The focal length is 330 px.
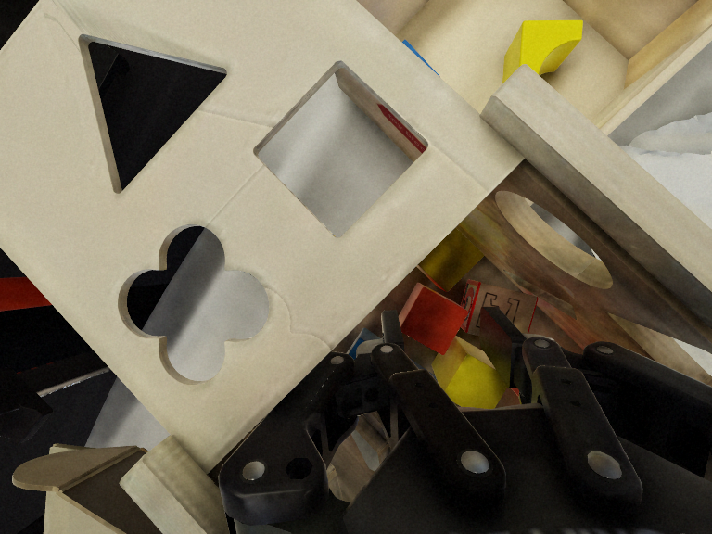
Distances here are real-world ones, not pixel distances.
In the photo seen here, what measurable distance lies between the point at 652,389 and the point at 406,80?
112 mm

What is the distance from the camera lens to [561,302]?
0.170 meters

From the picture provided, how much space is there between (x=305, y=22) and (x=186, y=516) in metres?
0.130

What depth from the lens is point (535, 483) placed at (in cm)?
7.0

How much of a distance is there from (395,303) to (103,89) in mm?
1222

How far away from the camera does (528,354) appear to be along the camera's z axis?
11.4cm

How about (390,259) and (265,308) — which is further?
(265,308)

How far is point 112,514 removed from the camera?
0.115m

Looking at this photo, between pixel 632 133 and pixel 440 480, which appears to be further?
pixel 632 133

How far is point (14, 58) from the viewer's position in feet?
0.327

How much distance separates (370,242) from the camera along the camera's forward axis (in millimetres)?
88

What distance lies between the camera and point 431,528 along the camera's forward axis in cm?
6.2

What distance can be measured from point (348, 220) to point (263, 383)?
144 mm

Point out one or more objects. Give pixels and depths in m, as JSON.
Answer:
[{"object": "yellow block", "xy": [547, 46], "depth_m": 0.172}, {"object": "red block", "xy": [442, 319], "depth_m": 0.167}]

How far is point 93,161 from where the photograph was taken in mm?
97

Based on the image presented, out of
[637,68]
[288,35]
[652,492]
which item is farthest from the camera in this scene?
[637,68]

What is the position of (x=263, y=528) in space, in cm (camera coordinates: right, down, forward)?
(-2.0, 5.7, 7.2)

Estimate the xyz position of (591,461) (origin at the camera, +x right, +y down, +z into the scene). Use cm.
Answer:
(4.7, 3.9, 6.7)
